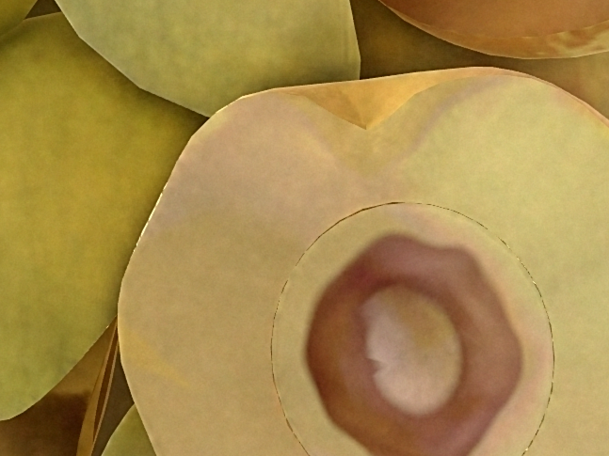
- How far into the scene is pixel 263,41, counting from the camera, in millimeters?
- Depth: 115 millimeters.
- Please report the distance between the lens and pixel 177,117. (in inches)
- That's 5.4 inches.
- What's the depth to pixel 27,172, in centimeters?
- I'd estimate 13.2 centimeters.
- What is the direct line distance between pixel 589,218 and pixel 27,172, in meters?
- The distance is about 0.069 meters.
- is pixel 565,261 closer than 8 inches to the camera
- Yes
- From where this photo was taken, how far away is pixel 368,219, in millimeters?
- Pixel 368,219 sits about 110 millimeters away.
